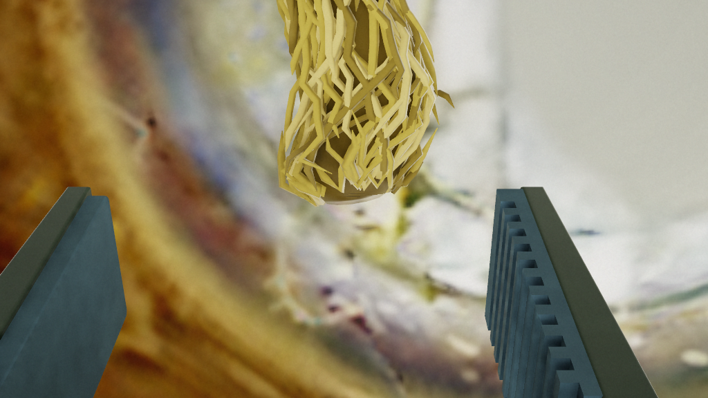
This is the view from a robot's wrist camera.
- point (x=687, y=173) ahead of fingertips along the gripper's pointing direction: 123 millimeters.
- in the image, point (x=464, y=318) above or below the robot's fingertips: Below.
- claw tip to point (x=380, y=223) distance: 141 millimeters.
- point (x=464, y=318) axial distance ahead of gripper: 122 millimeters.
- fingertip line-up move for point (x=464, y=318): 46 millimeters right, then 104 millimeters down.
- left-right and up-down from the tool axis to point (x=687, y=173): 114 millimeters right, then 47 millimeters down.
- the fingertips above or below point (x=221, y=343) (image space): Above.
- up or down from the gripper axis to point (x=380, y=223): Down.
